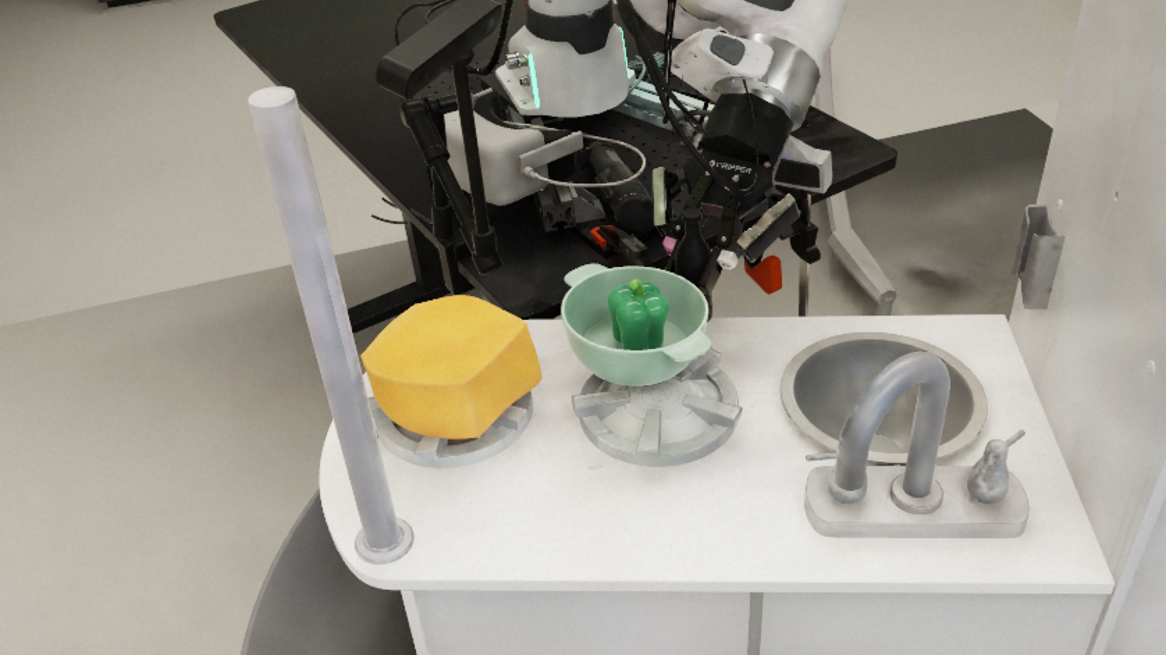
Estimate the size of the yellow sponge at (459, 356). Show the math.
Physical size ≈ 12.7 cm
Edges: (390, 418), (509, 313)
Apparent size = sqrt((509 - 390)^2 + (418 - 313)^2) = 159 px
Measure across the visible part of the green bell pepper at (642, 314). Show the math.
Physical size ≈ 4.8 cm
Edges: (609, 314), (667, 314)
Apparent size = 667 - 609 = 58 px
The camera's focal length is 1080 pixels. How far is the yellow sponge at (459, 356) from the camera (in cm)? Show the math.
Depth = focal length * physical size / apparent size = 1080 * 12.7 / 159 = 86.3 cm
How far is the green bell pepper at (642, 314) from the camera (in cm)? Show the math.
Depth = focal length * physical size / apparent size = 1080 * 4.8 / 58 = 89.4 cm
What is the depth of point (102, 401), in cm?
235.5
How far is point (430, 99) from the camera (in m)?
1.204
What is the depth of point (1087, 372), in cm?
77.3
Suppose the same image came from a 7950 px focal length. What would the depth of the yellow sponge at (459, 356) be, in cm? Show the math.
Depth = focal length * physical size / apparent size = 7950 * 12.7 / 159 = 635.0 cm
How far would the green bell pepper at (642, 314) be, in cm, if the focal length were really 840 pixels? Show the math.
Depth = focal length * physical size / apparent size = 840 * 4.8 / 58 = 69.5 cm
